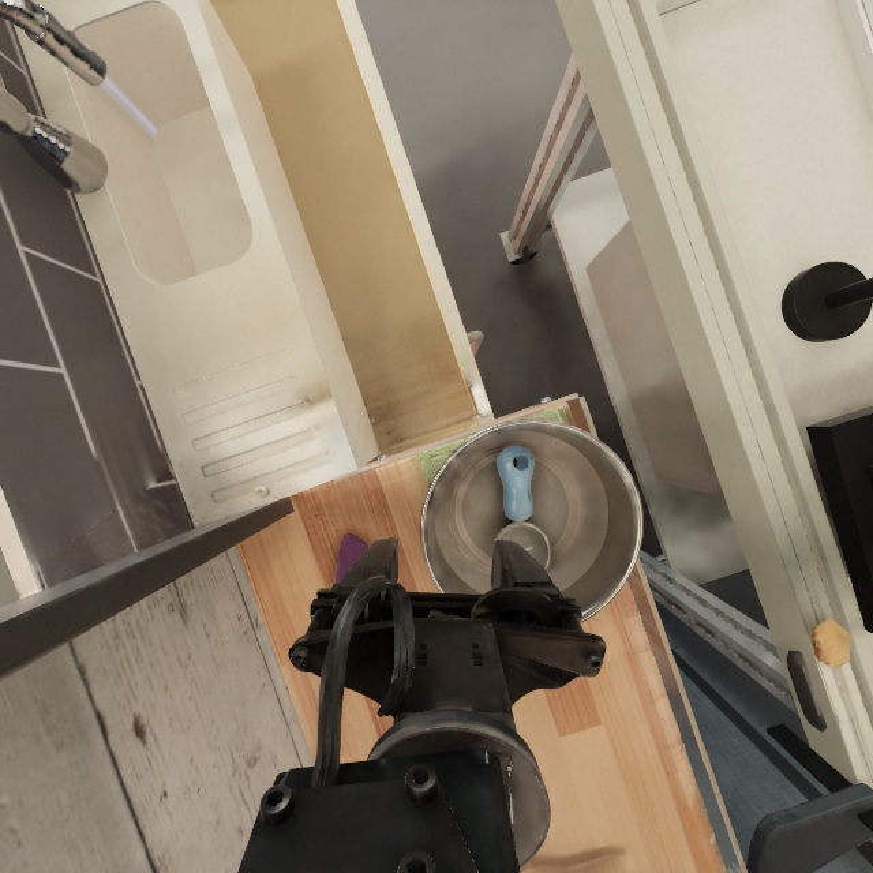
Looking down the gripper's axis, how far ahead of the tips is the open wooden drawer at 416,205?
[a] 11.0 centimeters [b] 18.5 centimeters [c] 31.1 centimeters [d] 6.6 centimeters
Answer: [b] 18.5 centimeters
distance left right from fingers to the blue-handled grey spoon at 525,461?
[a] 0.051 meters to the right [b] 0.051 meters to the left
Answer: [a] 0.051 meters to the right
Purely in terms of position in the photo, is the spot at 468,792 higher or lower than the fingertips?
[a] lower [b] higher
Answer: [a] lower
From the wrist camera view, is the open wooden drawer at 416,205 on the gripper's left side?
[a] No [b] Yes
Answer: [b] Yes
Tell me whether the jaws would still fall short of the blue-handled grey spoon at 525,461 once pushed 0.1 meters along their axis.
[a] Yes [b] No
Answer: [b] No
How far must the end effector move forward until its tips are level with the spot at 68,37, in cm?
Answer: 2.3 centimeters.
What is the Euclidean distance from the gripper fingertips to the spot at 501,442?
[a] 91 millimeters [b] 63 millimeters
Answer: [a] 91 millimeters
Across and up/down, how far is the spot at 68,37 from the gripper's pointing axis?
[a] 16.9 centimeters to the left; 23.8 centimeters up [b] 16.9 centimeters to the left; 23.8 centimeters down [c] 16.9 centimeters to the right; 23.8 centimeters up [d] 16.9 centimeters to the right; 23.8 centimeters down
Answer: [a] 16.9 centimeters to the left; 23.8 centimeters up
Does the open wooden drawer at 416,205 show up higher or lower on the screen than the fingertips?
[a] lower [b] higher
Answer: [b] higher
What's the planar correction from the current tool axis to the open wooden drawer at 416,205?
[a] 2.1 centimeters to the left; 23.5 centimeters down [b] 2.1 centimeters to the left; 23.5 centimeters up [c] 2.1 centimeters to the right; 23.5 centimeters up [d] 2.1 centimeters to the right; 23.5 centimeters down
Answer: [b] 2.1 centimeters to the left; 23.5 centimeters up
